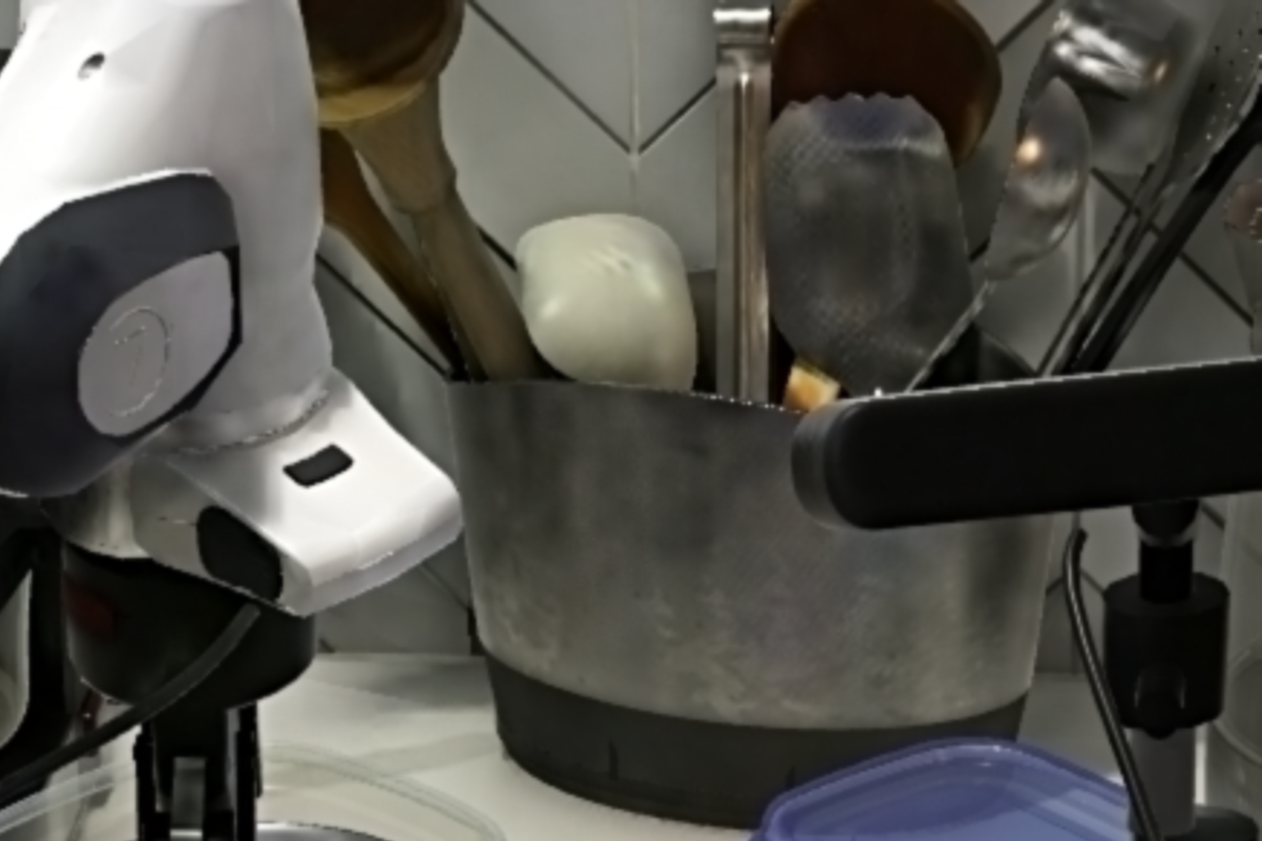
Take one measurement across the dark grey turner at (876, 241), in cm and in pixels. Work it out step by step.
Physical size ≈ 6.7 cm
Opposite edges: (765, 256), (963, 231)
Size in pixels = sqrt((963 - 765)^2 + (256 - 231)^2) = 200 px
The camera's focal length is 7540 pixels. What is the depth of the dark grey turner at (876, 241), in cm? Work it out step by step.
Depth = focal length * physical size / size in pixels = 7540 * 6.7 / 200 = 252.6 cm
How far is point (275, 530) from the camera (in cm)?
213.3
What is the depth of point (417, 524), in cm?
214.9
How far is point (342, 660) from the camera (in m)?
2.635
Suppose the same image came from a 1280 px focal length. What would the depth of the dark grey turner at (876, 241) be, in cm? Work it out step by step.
Depth = focal length * physical size / size in pixels = 1280 * 6.7 / 200 = 42.9 cm
